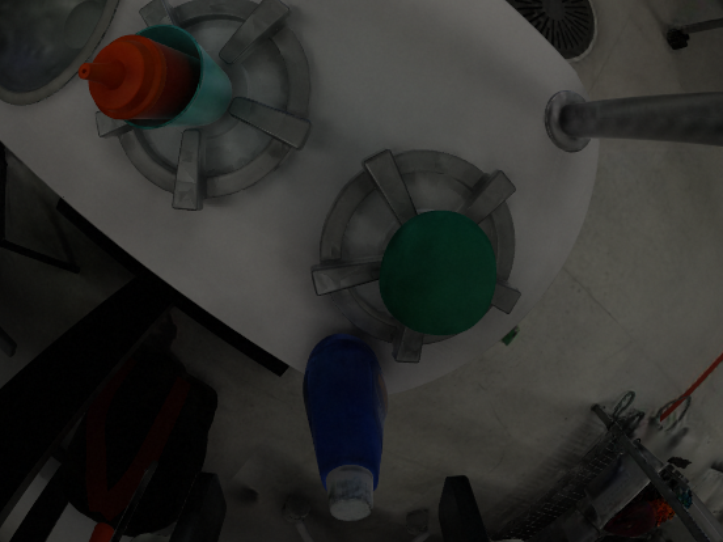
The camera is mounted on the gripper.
(1) What's the depth of the sink bowl near (63, 11) in this frame, in millimeters? Return JSON.
Solution: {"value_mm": 209}
(2) Distance, the red ketchup bottle near (115, 89) to the spot at pixel (232, 270), in millimeters? Return JSON.
Solution: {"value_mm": 151}
(3) For the red ketchup bottle near (115, 89) and the spot at pixel (356, 270), which is farther from the camera? Return JSON.
Solution: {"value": "spot at pixel (356, 270)"}
(4) Am I right that the blue bottle near (358, 386) is closer to the camera than the spot at pixel (514, 316), or not? Return JSON.
Solution: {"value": true}
(5) When you look at this photo, can you tell me which of the two, the spot at pixel (232, 270) or the spot at pixel (25, 371), is positioned farther away from the camera that took it? Return JSON.
Solution: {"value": "spot at pixel (25, 371)"}
(6) For this image, is the spot at pixel (208, 9) less than 320 mm away from the camera? Return JSON.
Solution: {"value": true}
